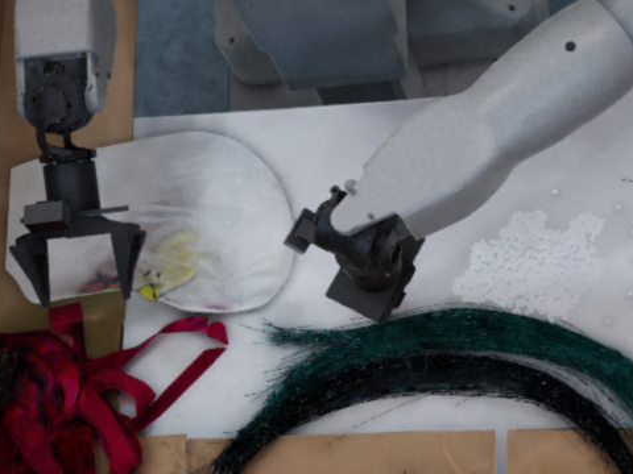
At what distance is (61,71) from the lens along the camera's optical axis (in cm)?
174.5

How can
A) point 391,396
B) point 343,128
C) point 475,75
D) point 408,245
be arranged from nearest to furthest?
point 408,245 → point 391,396 → point 343,128 → point 475,75

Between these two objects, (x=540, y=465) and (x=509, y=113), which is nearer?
(x=509, y=113)

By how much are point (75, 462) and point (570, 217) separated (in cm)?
62.7

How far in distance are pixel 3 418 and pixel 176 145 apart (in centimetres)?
37.7

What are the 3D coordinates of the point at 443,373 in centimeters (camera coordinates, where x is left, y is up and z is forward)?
(-14.1, -15.1, 179.4)

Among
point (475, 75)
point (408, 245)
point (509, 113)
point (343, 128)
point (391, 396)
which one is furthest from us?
point (475, 75)

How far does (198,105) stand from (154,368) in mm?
1029

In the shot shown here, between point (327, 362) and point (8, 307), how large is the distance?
0.401m

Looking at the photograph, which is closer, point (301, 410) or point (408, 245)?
point (408, 245)

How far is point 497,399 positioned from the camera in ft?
5.839

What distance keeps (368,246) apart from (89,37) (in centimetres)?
42.9

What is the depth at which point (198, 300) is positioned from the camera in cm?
187.1

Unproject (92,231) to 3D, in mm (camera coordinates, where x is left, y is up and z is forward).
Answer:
(240, 6, 1744)

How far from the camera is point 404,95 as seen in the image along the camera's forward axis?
225.4cm

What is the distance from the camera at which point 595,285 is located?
1798 mm

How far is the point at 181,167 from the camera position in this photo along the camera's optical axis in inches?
75.47

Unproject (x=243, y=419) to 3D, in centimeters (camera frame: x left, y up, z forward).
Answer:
(8.3, -20.7, 183.6)

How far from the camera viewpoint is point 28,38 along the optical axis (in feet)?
5.805

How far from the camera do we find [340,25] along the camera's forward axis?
78.66 inches

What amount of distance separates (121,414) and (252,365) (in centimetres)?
15.9

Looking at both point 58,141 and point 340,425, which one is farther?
point 58,141

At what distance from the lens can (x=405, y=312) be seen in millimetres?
1835
